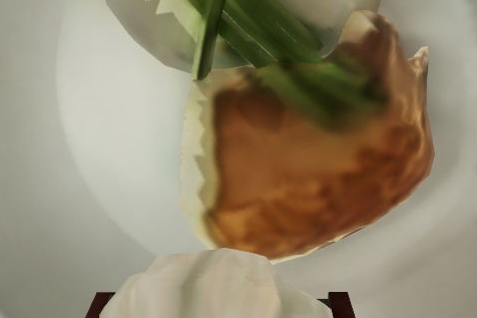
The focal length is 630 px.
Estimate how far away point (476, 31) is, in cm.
23.5
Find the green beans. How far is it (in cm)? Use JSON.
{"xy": [279, 39], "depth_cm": 20.3}
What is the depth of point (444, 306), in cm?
20.0
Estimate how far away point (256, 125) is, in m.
0.198
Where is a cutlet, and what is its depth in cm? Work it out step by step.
Pixel: (294, 195)
Endpoints: (179, 195), (426, 93)
Span in pixels = sqrt((426 - 179)^2 + (195 - 93)^2) = 267 px
Physical span: about 8.7 cm
Distance = focal length * physical span / span in pixels = 630 * 8.7 / 267 = 20.5 cm
